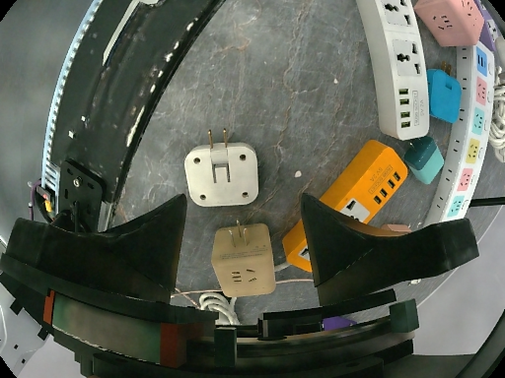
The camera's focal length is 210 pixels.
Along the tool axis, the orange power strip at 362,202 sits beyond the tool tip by 1.2 cm.
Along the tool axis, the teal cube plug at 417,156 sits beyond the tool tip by 4.5 cm.
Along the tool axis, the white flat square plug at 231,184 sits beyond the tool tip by 3.0 cm.
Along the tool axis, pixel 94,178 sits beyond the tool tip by 3.8 cm.
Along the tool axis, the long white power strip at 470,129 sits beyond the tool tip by 6.0 cm.
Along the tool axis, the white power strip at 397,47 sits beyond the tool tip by 8.6 cm.
